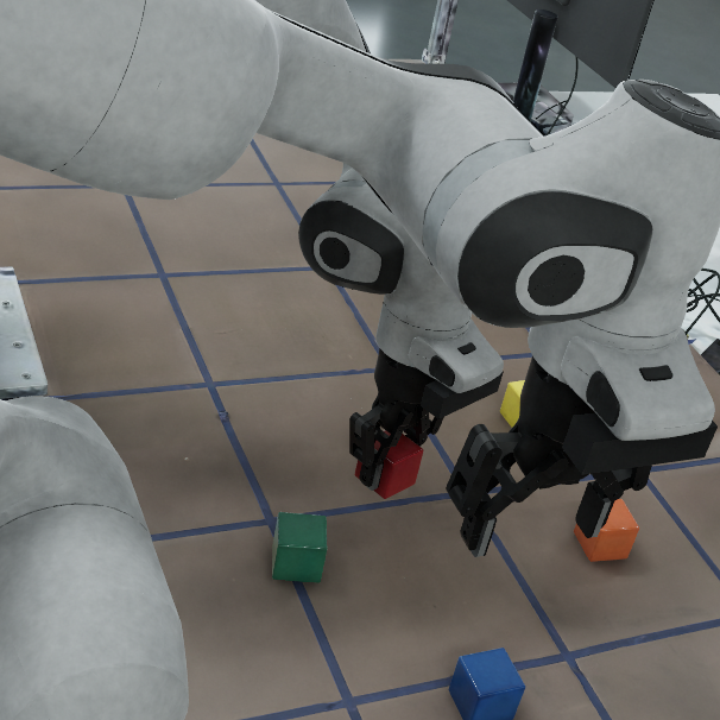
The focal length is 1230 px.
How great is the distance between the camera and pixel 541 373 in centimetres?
76.6

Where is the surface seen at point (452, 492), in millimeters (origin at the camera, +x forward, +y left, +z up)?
(809, -61, -88)

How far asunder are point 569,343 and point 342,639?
578 millimetres

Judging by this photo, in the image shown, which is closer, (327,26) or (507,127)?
(507,127)

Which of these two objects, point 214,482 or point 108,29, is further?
point 214,482

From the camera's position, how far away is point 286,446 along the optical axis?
1.427 metres

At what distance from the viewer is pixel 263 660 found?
1.169 meters

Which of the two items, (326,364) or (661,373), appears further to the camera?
(326,364)

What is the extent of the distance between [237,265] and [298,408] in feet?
1.038

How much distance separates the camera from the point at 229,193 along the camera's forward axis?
1884 mm

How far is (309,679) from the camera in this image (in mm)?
1160

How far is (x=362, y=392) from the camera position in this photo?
5.034 ft

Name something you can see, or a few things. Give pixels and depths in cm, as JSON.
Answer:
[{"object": "red block", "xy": [392, 475], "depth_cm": 128.7}, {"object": "green block", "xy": [300, 548], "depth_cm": 122.9}, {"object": "blue block", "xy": [488, 701], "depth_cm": 111.9}]

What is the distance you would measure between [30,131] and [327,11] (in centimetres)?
64.1

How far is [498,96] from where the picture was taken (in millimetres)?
711

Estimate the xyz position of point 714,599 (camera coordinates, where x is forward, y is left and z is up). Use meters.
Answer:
(1.337, -0.393, -0.266)

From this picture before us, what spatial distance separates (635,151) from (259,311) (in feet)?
3.397

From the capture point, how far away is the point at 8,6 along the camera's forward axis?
459mm
